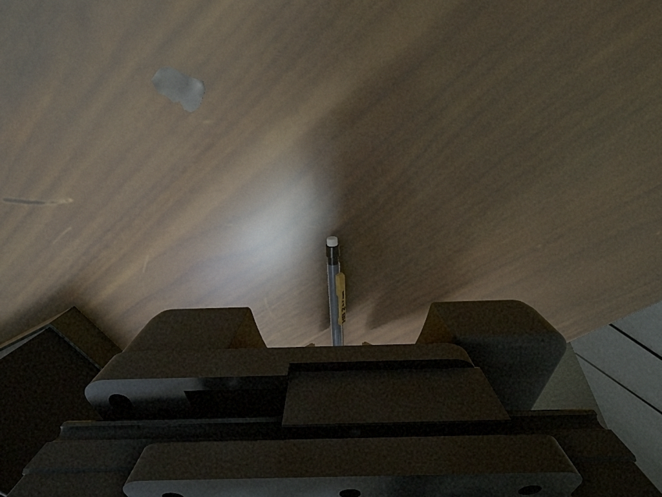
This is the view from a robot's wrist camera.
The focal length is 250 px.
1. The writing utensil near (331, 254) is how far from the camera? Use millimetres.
It's about 140 millimetres away.
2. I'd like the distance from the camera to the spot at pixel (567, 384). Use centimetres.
142 centimetres, roughly.
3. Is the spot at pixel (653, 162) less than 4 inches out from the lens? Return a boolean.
false
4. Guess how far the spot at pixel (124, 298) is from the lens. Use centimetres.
The camera is 16 centimetres from the spot at pixel (124, 298).
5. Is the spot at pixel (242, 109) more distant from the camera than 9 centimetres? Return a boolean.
true
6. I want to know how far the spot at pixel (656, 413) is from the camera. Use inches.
That's 37 inches.
